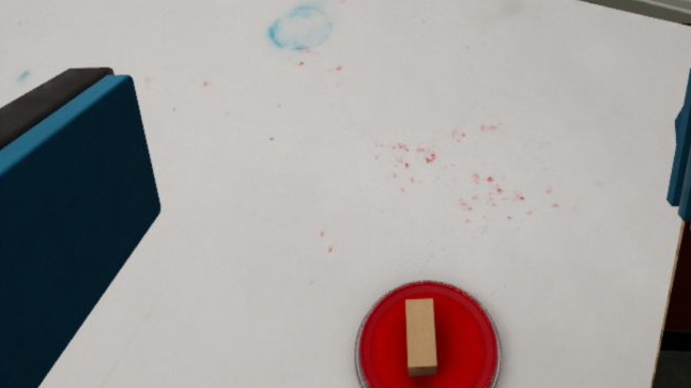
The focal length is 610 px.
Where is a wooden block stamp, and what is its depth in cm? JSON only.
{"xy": [418, 357], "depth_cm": 30.8}
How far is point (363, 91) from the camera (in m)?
0.447
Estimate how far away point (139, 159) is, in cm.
8.4
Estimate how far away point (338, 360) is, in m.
0.345
